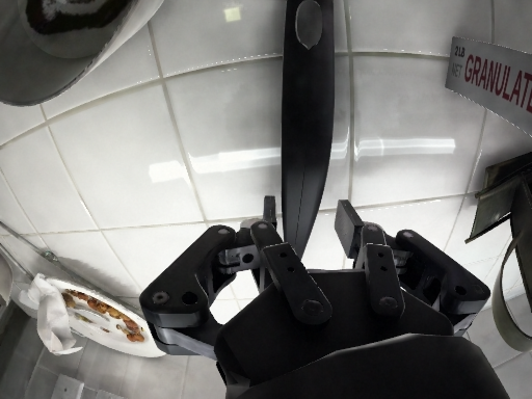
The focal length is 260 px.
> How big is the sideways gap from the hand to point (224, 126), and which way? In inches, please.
left by 2.0
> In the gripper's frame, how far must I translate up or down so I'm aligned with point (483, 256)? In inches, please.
down by 3.1
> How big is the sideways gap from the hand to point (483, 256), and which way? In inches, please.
right by 9.2
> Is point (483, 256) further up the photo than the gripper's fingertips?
no
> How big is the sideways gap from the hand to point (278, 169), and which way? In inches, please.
left by 0.7
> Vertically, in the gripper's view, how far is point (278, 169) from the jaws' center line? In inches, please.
up by 1.0
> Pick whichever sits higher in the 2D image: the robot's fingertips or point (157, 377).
the robot's fingertips
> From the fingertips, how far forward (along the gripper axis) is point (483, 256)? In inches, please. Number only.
1.2
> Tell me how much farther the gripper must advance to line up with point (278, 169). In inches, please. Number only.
0.5
